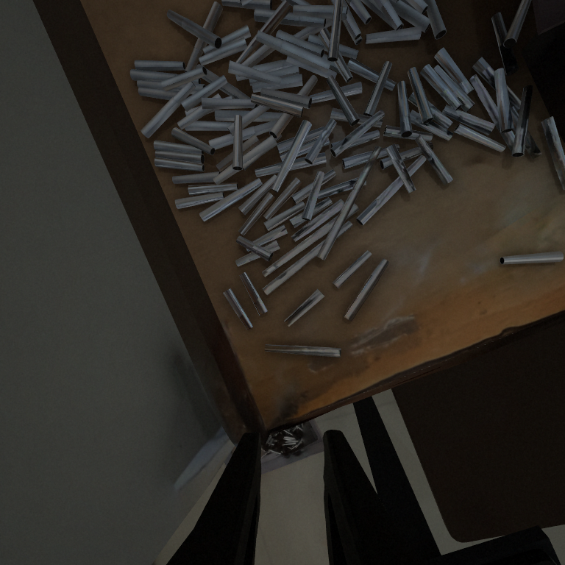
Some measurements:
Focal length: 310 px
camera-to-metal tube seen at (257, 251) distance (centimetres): 25.3
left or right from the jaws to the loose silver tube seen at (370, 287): right
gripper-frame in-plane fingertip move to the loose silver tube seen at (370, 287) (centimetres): right 6.8 and down 2.7
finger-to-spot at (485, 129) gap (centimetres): 27.3
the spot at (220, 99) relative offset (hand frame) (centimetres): left 5.5, up 11.2 and forward 22.1
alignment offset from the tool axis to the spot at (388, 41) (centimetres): right 8.1 and up 15.5
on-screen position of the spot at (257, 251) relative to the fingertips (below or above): above
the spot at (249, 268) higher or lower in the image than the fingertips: higher
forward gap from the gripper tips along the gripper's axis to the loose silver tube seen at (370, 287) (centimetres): 16.4
